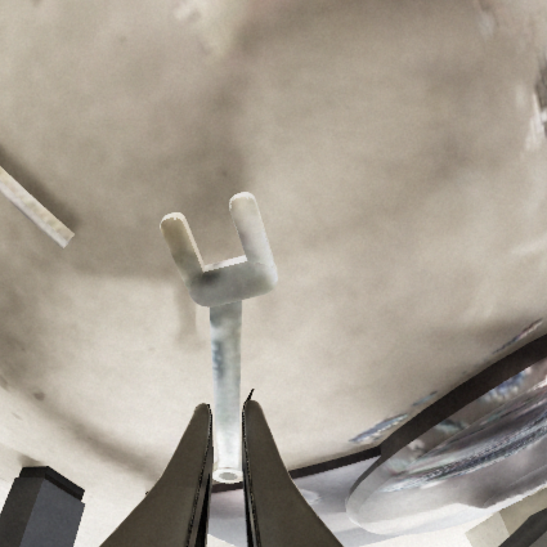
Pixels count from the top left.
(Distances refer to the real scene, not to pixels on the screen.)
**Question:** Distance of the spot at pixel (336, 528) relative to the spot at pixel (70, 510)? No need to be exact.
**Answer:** ~24 cm

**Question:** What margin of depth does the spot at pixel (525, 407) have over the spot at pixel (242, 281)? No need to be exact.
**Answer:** ~9 cm

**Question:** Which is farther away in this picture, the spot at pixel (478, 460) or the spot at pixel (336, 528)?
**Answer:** the spot at pixel (336, 528)

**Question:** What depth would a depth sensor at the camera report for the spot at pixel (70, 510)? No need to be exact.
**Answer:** ~23 cm

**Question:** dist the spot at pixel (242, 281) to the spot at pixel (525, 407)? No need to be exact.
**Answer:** ~19 cm

